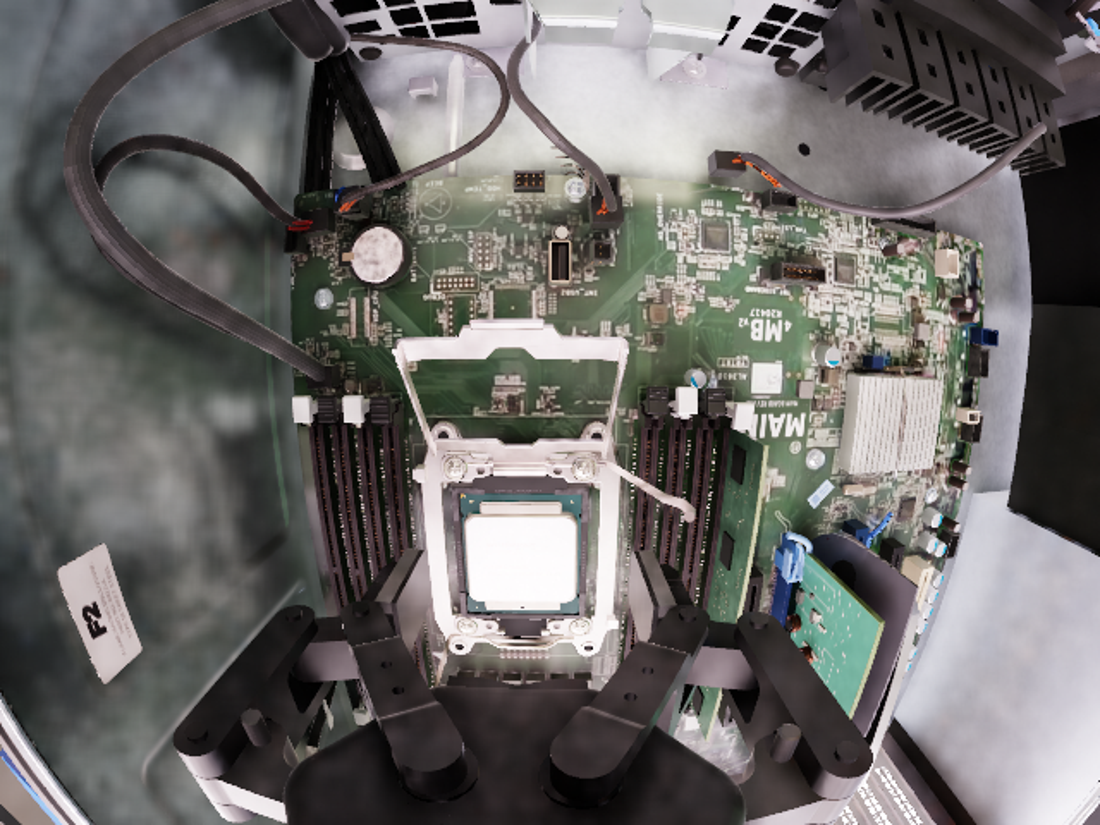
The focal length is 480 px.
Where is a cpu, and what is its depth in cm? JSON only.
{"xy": [543, 576], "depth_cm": 17.7}
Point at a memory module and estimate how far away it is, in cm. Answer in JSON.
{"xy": [734, 556], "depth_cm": 16.0}
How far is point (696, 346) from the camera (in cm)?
17.0
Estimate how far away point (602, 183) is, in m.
0.125
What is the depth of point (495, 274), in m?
0.165
